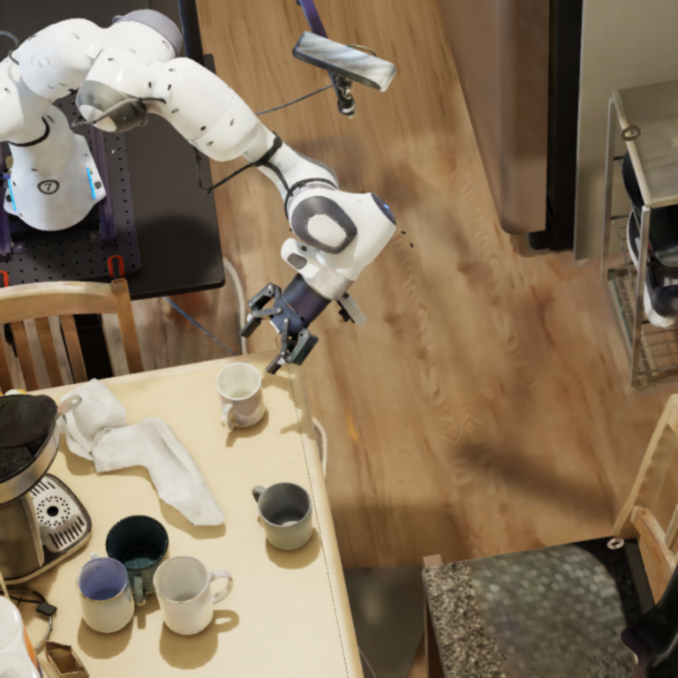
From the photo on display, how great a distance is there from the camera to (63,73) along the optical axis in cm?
403.9

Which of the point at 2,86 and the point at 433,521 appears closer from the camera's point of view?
the point at 2,86

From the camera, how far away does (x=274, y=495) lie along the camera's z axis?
13.680 ft

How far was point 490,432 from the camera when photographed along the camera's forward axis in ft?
17.085

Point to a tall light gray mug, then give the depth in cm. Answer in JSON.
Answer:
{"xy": [179, 608], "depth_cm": 400.7}

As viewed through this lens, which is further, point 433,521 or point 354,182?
point 354,182

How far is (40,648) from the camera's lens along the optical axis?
4090 mm

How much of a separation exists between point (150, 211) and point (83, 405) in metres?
0.486

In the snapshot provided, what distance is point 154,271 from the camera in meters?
4.521

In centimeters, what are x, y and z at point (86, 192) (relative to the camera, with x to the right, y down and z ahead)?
(-46.0, -26.7, 450.8)

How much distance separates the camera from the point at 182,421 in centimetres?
433.8

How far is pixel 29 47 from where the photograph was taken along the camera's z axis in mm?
4110

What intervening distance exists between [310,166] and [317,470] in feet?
1.737

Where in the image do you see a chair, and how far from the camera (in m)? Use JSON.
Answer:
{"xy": [51, 300], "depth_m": 4.400}

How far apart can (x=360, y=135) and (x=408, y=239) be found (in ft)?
1.053

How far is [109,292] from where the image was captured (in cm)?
438.4

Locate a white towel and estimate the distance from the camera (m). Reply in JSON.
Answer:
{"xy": [105, 440], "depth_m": 4.291}

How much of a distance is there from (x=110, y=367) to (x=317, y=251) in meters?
0.804

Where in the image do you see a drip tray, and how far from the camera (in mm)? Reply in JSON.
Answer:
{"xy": [48, 531], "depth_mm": 4202}

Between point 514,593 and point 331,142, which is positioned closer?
point 514,593

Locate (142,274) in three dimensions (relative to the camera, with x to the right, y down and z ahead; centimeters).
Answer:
(-35.9, -11.9, 451.9)
